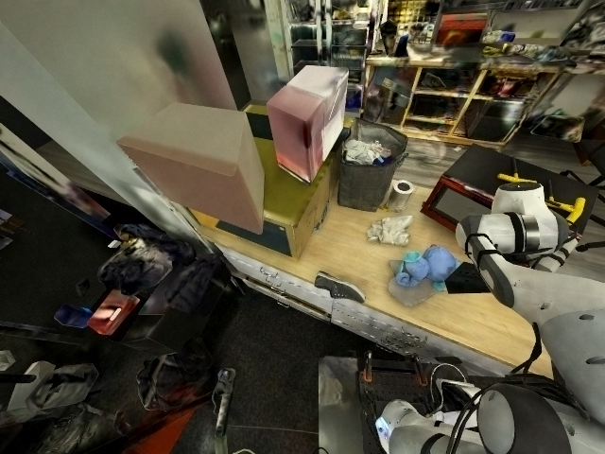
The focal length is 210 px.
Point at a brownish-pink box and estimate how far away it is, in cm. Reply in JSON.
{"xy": [225, 158], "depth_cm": 58.1}
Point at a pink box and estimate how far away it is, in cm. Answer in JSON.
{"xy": [293, 136], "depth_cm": 74.7}
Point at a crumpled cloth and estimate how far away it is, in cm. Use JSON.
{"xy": [360, 155], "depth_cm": 103.5}
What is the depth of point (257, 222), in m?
0.728
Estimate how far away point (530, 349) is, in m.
0.767
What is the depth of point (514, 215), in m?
0.454
